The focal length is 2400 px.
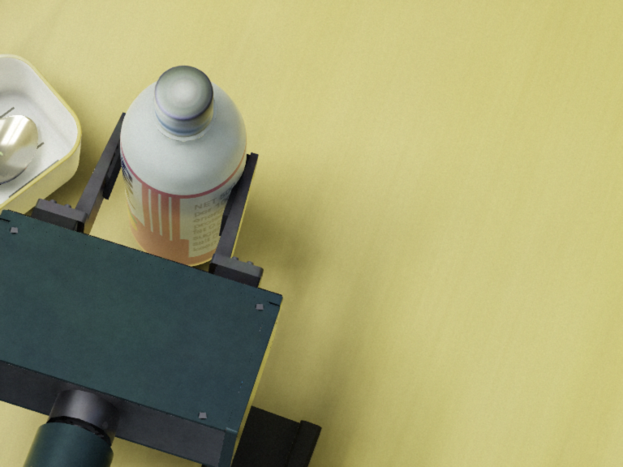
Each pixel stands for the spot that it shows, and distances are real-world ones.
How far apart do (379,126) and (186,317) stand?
247mm

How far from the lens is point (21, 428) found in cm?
133.4

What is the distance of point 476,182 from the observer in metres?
1.393

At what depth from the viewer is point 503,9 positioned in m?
1.428

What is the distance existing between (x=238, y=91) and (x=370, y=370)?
184 mm

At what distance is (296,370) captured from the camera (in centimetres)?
135.2

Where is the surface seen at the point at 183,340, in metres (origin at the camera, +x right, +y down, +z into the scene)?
(-0.064, 0.053, 1.195)

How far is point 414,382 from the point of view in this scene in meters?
1.354

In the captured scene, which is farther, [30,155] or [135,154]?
[30,155]

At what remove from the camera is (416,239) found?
1380mm

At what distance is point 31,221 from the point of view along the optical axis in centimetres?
121.9

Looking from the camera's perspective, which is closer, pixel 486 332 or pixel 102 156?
pixel 102 156

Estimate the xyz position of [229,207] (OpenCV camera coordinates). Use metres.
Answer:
(-0.043, -0.013, 1.250)

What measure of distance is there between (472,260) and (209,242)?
0.524ft

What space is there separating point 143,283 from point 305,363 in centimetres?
17.3

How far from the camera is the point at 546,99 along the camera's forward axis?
1.411m

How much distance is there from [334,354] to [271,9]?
21.4 cm

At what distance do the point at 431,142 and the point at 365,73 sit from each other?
0.188 feet

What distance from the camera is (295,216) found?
138.1cm

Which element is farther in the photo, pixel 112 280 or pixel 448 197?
pixel 448 197

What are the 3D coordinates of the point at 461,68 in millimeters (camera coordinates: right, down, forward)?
(89, -97, 1414)
